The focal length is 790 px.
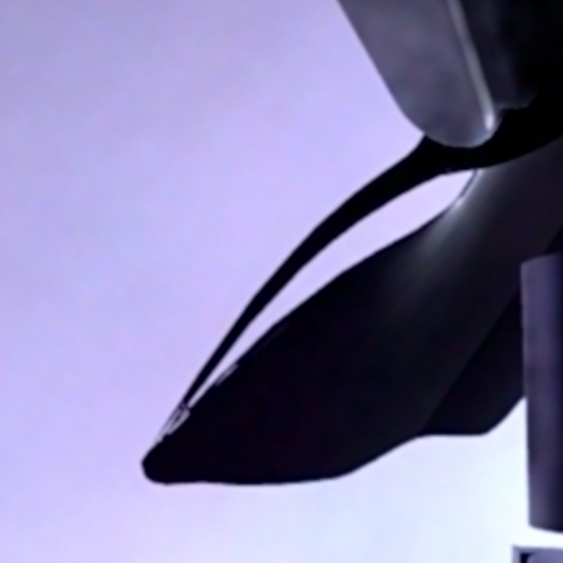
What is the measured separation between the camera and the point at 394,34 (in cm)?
8.2

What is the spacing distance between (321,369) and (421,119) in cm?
5.1

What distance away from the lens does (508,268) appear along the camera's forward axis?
0.522 ft

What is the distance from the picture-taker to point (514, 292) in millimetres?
166

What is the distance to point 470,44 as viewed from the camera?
0.253ft

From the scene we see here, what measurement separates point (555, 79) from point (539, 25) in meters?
0.02

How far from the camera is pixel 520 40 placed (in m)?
0.08

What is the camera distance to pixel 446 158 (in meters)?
0.10

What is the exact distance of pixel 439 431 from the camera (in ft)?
0.55

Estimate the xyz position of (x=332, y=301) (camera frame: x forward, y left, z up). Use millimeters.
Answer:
(120, -8, -3)

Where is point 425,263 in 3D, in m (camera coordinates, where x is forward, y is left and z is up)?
(0.129, -0.024, 0.003)

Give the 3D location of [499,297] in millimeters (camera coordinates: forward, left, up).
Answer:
(162, -46, -3)

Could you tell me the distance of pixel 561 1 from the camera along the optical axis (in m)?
0.08

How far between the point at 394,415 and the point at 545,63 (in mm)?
87

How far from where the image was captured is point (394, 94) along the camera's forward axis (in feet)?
0.30
